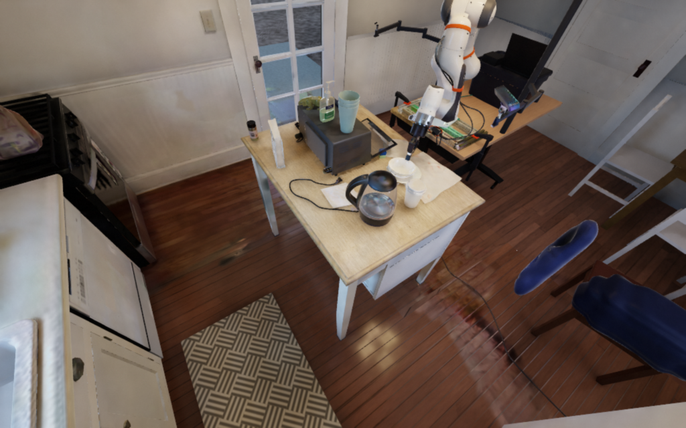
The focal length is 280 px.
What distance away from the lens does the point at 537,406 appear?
1.540 meters

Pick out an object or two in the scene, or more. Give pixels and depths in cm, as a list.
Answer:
- toaster oven (343, 149): 123.8 cm
- glass electric kettle (379, 200): 104.4 cm
- white bowl (406, 168): 139.0 cm
- chair (607, 305): 128.5 cm

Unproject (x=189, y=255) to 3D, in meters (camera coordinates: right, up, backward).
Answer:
(-1.139, -0.307, -2.052)

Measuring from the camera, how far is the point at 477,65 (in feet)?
4.627

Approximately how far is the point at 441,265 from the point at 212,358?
65.26 inches

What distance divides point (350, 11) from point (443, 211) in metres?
2.138

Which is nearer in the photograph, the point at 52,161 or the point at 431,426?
the point at 52,161

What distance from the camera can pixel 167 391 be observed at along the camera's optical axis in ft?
4.701

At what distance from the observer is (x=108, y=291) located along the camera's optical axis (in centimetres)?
130.4

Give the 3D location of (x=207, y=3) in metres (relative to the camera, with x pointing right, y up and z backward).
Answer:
(-0.900, 1.398, -1.831)

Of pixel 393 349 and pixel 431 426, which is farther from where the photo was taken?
pixel 393 349

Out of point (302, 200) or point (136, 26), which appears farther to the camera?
point (136, 26)

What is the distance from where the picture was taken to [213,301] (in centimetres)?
183.4

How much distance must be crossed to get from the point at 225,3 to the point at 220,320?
6.929 feet

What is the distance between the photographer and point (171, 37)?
1.847 metres

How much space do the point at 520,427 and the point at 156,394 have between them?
5.626 feet

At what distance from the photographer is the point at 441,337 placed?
5.764 ft

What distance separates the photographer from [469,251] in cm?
218.9
